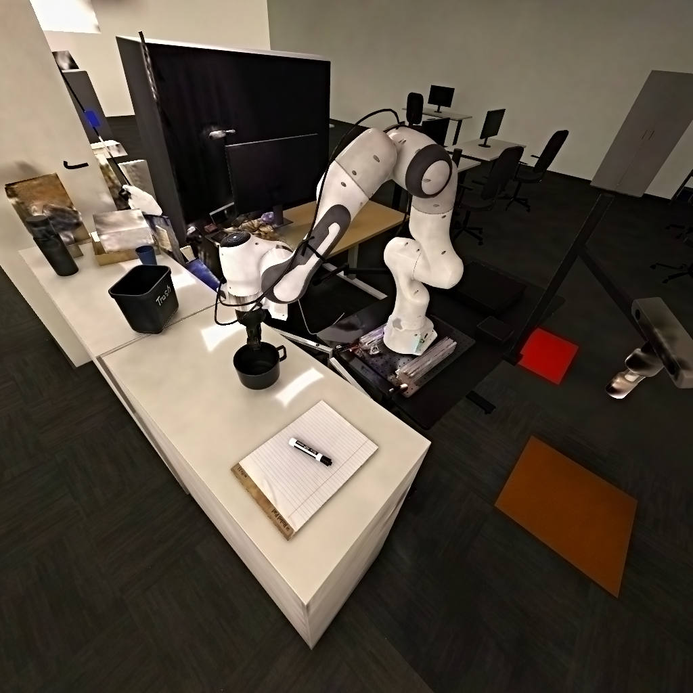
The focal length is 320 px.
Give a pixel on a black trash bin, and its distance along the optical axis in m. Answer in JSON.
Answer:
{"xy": [141, 306], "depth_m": 0.996}

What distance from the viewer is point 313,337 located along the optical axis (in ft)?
8.87

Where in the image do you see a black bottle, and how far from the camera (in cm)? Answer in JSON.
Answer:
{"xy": [63, 258], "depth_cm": 127.1}

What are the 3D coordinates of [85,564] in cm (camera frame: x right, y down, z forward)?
(-119.9, 100.0, 148.1)

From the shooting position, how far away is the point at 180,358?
3.360 feet

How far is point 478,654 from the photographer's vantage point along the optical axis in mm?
1340

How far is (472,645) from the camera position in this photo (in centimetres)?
135.9

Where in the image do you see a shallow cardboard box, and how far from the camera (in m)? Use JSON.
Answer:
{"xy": [128, 254], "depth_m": 1.410}

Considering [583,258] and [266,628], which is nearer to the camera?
[583,258]

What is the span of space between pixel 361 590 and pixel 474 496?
783 millimetres

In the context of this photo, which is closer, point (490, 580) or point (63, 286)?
point (63, 286)

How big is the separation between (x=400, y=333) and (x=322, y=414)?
1.410ft

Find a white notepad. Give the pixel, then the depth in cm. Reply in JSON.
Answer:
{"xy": [287, 468], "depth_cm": 77.8}

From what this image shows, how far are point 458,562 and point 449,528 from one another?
0.15m

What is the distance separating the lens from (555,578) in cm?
155.3

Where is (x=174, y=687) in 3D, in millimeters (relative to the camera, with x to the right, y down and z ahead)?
(-650, 1292, 1222)

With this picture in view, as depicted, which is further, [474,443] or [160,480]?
[474,443]

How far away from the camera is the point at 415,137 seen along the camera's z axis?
685 millimetres

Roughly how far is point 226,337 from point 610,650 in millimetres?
2053

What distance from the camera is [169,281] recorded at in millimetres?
1097

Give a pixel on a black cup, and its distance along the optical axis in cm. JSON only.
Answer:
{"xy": [252, 369], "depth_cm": 98.0}

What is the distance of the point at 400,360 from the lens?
125.3cm
